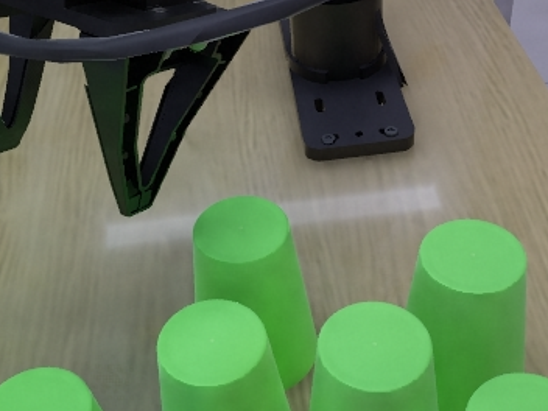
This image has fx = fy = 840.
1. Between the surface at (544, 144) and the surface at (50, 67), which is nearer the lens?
The surface at (544, 144).
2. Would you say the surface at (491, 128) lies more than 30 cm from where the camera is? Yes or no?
Yes.
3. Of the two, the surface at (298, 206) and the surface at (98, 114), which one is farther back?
The surface at (298, 206).
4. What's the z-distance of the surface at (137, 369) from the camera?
About 42.0 cm.
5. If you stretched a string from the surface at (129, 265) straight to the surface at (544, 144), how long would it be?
About 26.4 cm.
